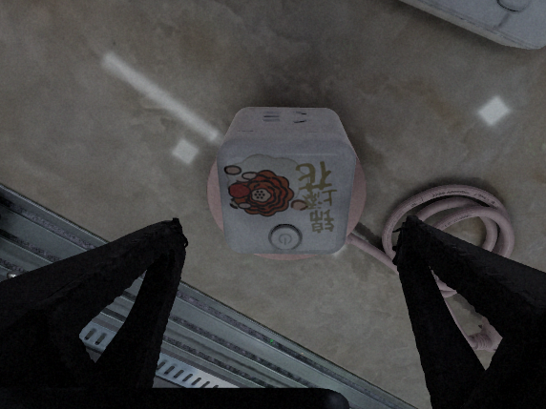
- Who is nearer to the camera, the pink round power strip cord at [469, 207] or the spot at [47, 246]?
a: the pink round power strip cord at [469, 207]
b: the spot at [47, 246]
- a
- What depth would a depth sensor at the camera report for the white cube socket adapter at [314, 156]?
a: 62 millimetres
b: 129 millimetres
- b
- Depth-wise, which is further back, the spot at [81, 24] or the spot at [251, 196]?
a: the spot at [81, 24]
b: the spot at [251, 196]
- a
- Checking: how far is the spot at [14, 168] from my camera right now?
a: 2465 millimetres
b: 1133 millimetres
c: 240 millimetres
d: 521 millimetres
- c
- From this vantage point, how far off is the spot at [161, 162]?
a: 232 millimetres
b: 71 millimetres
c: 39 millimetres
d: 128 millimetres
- a
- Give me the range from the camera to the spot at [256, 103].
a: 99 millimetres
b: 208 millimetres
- b
